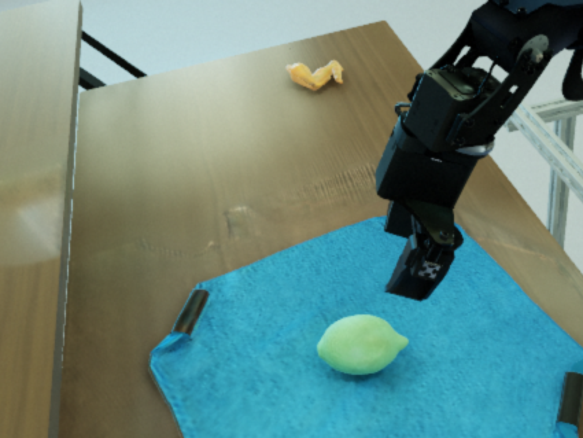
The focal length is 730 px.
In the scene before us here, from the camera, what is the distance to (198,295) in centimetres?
62.7

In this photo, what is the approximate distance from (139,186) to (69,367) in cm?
24.5

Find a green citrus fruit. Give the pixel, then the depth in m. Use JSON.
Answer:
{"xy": [366, 341], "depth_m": 0.518}

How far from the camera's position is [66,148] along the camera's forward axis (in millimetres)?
624

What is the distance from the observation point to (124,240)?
0.720 metres

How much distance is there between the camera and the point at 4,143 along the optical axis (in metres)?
0.649

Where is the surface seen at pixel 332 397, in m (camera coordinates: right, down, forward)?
(0.030, 0.130, 0.533)

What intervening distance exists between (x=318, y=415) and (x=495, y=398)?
12.4cm

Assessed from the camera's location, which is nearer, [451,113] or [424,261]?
[451,113]

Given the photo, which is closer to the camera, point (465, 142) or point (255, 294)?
point (465, 142)

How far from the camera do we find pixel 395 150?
0.420 m

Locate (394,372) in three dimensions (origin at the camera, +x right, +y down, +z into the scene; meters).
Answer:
(0.076, 0.113, 0.541)

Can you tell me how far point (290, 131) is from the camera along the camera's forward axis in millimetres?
826

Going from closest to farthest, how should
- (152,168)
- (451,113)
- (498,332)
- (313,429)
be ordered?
(451,113)
(313,429)
(498,332)
(152,168)

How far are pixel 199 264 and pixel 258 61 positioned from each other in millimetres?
391

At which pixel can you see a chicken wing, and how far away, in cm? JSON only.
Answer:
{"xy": [307, 80], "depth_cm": 88.1}

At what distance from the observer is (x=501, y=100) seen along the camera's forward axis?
385mm

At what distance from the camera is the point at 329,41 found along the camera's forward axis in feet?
3.224

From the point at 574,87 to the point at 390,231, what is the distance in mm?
159
